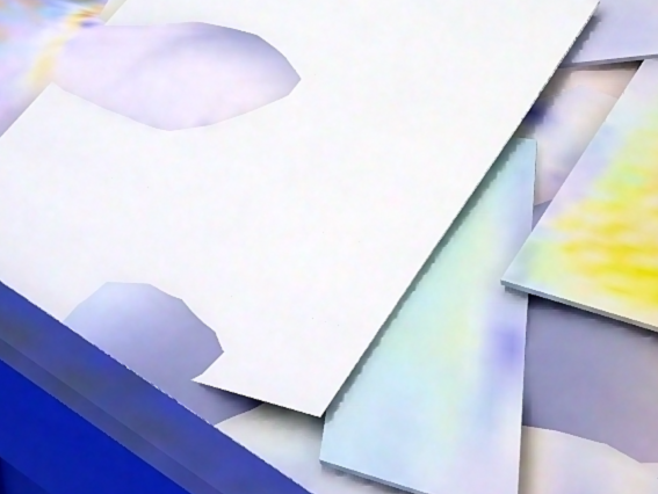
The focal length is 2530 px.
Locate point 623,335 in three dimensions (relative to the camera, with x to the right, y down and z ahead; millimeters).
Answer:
(90, 27, 771)

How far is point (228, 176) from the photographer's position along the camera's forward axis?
838 mm

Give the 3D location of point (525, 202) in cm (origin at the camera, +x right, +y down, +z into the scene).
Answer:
(6.4, -1.5, 83.0)

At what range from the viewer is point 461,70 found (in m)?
0.879

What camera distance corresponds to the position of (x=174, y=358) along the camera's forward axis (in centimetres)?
76.6

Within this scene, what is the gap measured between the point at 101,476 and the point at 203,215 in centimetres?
22.9

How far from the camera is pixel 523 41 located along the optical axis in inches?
35.06

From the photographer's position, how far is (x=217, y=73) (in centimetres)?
87.7

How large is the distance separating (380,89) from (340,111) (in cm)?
1.8

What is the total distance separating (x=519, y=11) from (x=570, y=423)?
0.205m

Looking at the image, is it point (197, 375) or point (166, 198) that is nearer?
point (197, 375)

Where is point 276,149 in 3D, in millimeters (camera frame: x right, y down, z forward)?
(-17, -33, 849)

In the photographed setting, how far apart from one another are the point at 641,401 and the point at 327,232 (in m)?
0.121

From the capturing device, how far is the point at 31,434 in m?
0.619

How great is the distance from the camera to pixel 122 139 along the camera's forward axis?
85.7 cm

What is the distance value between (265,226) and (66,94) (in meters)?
0.105

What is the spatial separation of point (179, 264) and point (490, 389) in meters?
0.113

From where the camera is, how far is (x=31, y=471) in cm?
62.9

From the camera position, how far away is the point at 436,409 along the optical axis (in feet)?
2.464
